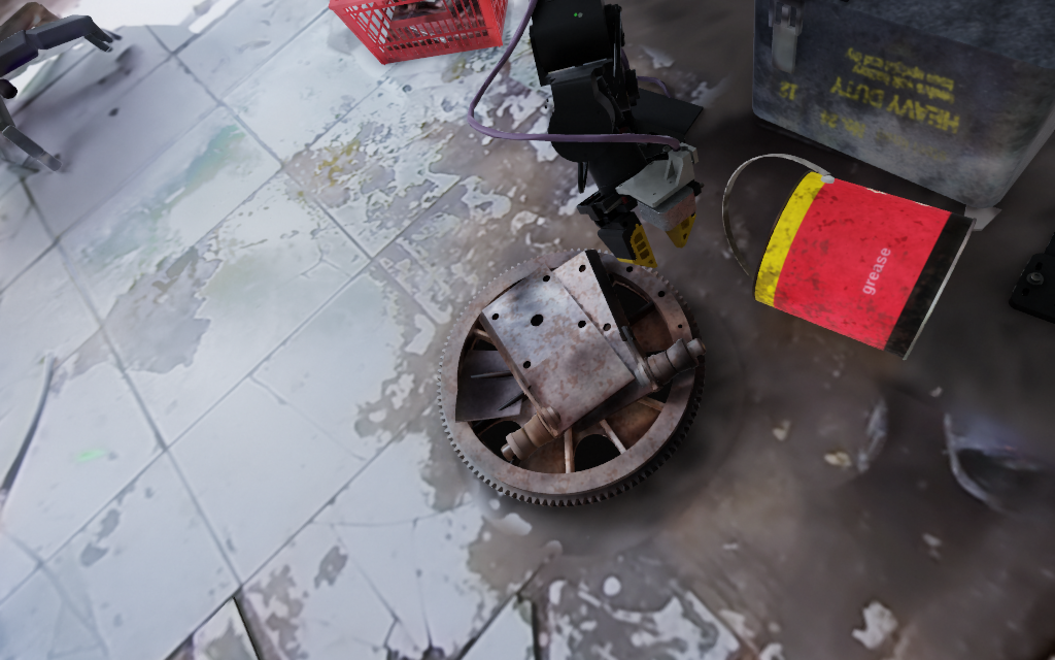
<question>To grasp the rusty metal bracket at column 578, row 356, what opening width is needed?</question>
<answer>10.9 cm.</answer>
